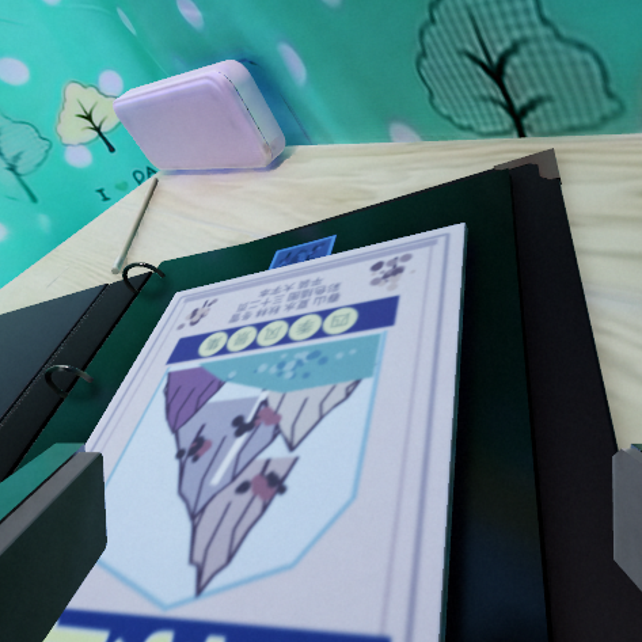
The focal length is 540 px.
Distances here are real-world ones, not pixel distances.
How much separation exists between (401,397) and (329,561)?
0.170 feet

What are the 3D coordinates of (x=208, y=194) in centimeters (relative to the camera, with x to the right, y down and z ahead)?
(-9.4, -10.6, 44.9)

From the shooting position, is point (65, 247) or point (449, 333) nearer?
point (449, 333)

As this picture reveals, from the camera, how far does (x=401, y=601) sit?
0.124m

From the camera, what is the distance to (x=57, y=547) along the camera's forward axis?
0.063 m

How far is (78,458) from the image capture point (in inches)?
2.88

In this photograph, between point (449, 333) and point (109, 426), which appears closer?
point (449, 333)

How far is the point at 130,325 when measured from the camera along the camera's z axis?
11.61 inches

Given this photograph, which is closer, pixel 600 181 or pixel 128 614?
pixel 128 614

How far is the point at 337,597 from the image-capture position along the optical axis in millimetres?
132

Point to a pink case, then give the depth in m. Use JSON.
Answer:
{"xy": [224, 120], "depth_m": 0.410}

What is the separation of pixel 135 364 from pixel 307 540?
14.6cm

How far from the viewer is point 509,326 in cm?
17.8

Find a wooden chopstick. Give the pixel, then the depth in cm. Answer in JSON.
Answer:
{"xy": [135, 224], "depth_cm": 46.1}

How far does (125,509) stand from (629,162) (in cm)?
24.0

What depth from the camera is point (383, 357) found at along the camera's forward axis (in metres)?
0.184

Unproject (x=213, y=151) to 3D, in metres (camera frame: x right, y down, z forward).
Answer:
(-0.092, -0.146, 0.458)

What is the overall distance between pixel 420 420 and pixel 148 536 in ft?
0.304

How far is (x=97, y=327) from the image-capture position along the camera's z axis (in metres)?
0.340
